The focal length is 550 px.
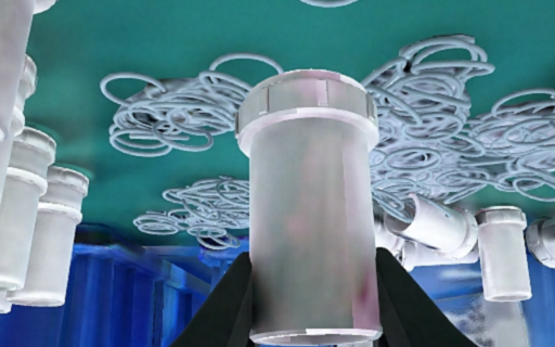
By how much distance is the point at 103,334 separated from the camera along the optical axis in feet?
1.173

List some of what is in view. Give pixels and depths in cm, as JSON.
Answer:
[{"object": "white fitting", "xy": [302, 239], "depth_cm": 9.6}]

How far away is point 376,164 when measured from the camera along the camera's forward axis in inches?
9.70

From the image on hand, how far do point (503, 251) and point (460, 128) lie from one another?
0.125 meters

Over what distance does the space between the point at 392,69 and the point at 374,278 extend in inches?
3.85

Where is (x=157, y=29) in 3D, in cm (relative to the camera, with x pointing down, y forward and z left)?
(-4.2, 16.4, 3.5)

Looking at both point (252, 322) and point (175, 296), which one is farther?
point (175, 296)

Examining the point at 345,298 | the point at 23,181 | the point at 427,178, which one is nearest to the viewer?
the point at 345,298

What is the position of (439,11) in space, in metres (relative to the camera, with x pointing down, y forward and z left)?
(-0.045, 0.153, -0.045)

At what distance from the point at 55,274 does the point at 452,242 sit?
0.654ft

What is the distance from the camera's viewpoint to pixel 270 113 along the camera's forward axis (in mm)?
105

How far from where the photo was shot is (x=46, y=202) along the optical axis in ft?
0.846

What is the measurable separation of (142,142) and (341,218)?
0.520 ft

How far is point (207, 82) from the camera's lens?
187 millimetres

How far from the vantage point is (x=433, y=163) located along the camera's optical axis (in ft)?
0.783

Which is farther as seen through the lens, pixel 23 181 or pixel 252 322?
pixel 23 181

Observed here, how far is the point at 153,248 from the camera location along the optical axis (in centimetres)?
43.3

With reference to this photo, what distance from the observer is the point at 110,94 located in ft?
0.641
